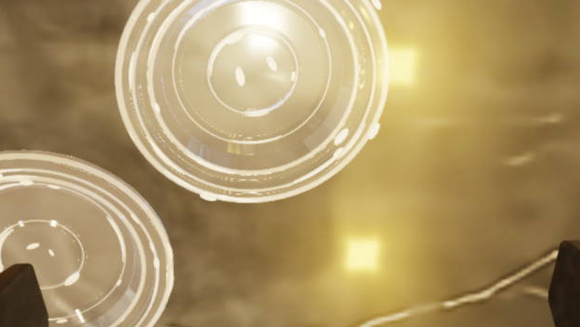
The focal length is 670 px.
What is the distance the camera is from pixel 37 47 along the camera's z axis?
0.205 meters

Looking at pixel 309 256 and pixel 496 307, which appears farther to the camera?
pixel 496 307

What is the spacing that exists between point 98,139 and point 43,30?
0.039 meters

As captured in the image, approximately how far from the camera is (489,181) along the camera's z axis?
255 millimetres

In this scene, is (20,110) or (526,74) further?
(526,74)

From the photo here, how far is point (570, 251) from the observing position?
0.110 meters

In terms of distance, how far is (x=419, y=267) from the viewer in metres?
0.269

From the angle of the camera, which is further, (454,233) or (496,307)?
(496,307)

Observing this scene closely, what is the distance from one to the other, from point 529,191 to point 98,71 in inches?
6.51

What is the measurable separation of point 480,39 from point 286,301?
0.405 ft

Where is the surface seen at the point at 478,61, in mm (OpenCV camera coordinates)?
(65, -35, 230)

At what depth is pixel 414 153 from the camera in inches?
9.59

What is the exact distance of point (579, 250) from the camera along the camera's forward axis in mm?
107

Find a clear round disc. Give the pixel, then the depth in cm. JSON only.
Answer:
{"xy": [275, 66], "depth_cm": 21.6}

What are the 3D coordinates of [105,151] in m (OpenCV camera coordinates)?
(-0.061, -0.004, 0.225)

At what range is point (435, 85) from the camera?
0.760 feet

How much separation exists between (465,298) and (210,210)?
0.381ft

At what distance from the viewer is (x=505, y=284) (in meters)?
0.281
